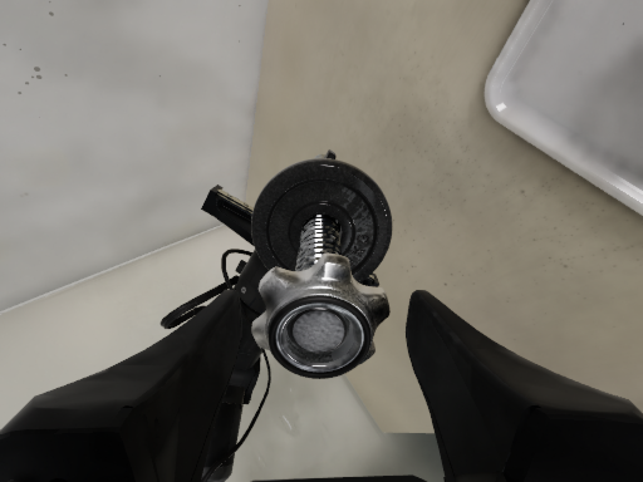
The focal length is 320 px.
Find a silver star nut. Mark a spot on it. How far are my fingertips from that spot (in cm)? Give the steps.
Where the fingertips would meet: at (324, 311), depth ≈ 12.5 cm
Silver star nut: at (340, 293), depth ≈ 11.1 cm
Forward = object depth - fingertip depth = 11.1 - 12.5 = -1.4 cm
Right of the fingertips ≈ 0.5 cm
Down from the fingertips ≈ -0.9 cm
Total distance = √(forward² + right² + down²) = √((-1.4)² + 0.5² + (-0.9)²) = 1.7 cm
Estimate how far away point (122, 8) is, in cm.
39.5
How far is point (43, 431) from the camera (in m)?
0.05
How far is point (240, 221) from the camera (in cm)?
26.3
